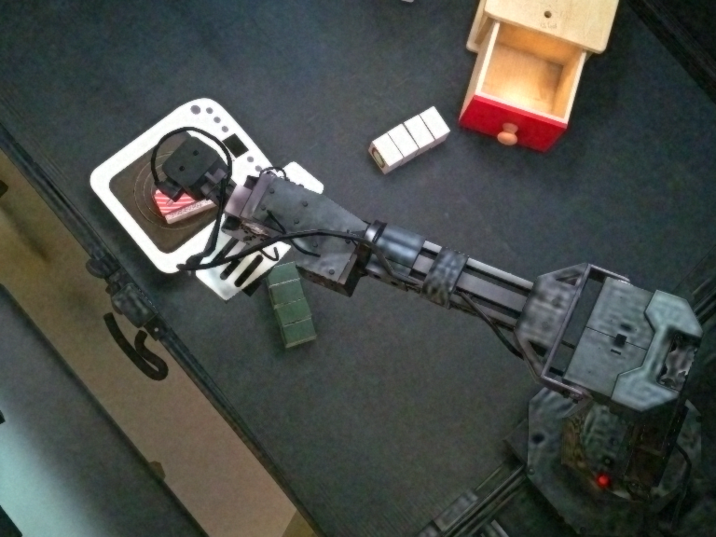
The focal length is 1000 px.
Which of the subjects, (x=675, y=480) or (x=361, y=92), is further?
(x=361, y=92)

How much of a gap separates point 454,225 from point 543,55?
0.805 ft

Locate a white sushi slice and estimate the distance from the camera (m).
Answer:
(416, 124), 1.198 m

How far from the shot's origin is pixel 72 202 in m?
1.172

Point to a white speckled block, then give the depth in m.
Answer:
(184,212), 1.129 m

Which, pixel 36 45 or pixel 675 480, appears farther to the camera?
pixel 36 45

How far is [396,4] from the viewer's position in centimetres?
126.7

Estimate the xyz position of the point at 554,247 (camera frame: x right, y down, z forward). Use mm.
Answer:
(241, -26, 1225)

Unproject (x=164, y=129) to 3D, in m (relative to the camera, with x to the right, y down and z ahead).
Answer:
(-0.226, -0.163, 1.168)

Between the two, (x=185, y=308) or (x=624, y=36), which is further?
(x=624, y=36)

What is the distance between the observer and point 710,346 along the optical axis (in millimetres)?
1222

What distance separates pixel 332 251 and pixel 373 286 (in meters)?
0.378

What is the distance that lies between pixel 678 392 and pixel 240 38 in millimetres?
735

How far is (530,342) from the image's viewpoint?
77.4 cm

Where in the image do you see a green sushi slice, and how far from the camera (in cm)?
(283, 296), 114.0 cm

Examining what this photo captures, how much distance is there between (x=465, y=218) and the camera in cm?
122.0

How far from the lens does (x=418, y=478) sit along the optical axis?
115.2 centimetres

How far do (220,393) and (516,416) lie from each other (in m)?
0.347

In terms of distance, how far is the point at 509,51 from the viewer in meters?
1.257

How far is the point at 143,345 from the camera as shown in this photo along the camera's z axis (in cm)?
115.2
